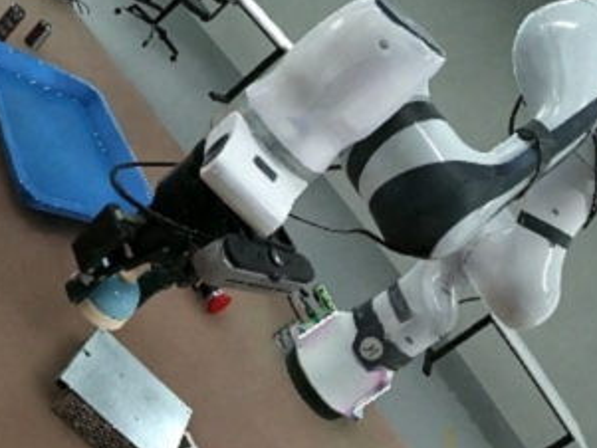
(1) From the camera's viewpoint, is pixel x=135, y=110 closer in than the silver metal box @ x=118, y=379?
Solution: No
(2) Depth-wise, which is further back, pixel x=62, y=177 or pixel x=161, y=413?
Solution: My answer is pixel x=62, y=177.
(3) Would pixel x=20, y=300 be farther from the viewpoint than pixel x=429, y=141?
Solution: Yes
(4) Estimate the camera's range to pixel x=121, y=425.
Solution: Approximately 0.494 m.
(5) what depth is pixel x=92, y=433 at
Solution: Somewhere near 0.491 m.
